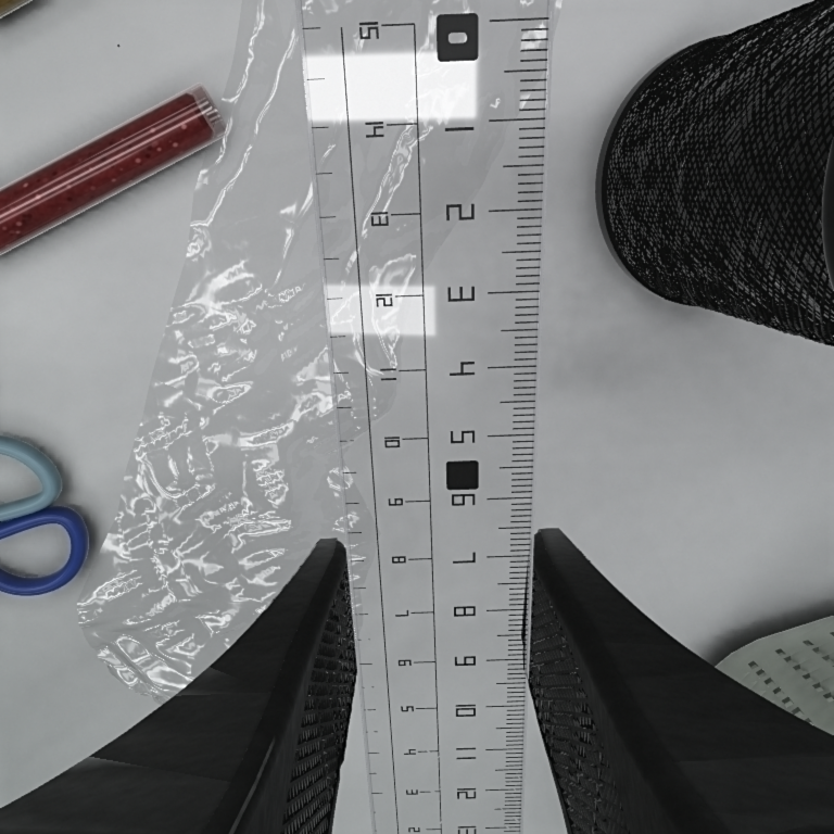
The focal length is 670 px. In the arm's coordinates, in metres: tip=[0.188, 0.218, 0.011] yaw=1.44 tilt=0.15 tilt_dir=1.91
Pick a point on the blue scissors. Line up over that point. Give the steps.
Blue scissors: pixel (29, 509)
Going straight down, the gripper lands at: (384, 402)
Error right in the picture ≈ -0.115 m
Error up in the picture ≈ -0.028 m
Picture right, in the arm's axes = (cos(yaw), sin(yaw)) = (cos(1.44), sin(1.44)) = (0.130, 0.991)
Picture up, in the arm's axes = (-sin(yaw), cos(yaw)) = (-0.991, 0.130)
Move = error right * picture right + error up * picture up = -0.115 * (0.130, 0.991) + (-0.028) * (-0.991, 0.130) = (0.013, -0.118) m
Goal = tip + move = (0.188, 0.218) + (0.013, -0.118) = (0.201, 0.100) m
Distance to move = sqrt(0.013^2 + (-0.118)^2) = 0.119 m
Lined up already (within 0.02 m)? 0.119 >= 0.02, so no
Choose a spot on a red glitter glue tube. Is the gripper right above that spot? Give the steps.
Red glitter glue tube: pixel (113, 166)
Going straight down, the gripper lands at: (384, 402)
Error right in the picture ≈ -0.069 m
Error up in the picture ≈ 0.074 m
Picture right, in the arm's axes = (cos(yaw), sin(yaw)) = (cos(1.44), sin(1.44)) = (0.130, 0.991)
Picture up, in the arm's axes = (-sin(yaw), cos(yaw)) = (-0.991, 0.130)
Move = error right * picture right + error up * picture up = -0.069 * (0.130, 0.991) + 0.074 * (-0.991, 0.130) = (-0.082, -0.059) m
Goal = tip + move = (0.188, 0.218) + (-0.082, -0.059) = (0.106, 0.159) m
Distance to move = sqrt((-0.082)^2 + (-0.059)^2) = 0.101 m
Lined up (within 0.02 m)? 0.101 >= 0.02, so no
